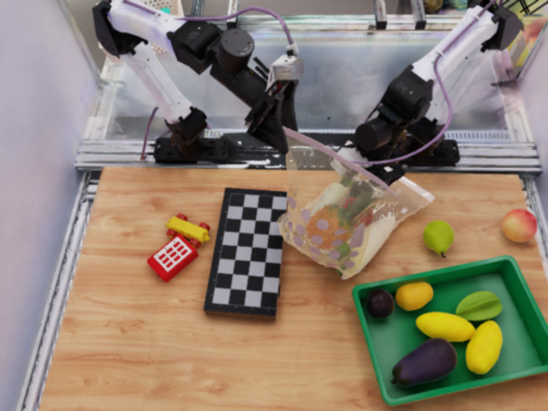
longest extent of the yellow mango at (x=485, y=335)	112 mm
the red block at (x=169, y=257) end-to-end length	105 mm
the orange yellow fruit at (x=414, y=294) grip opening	54 mm
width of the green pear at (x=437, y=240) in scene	68 mm
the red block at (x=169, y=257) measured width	71 mm
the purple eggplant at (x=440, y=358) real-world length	142 mm
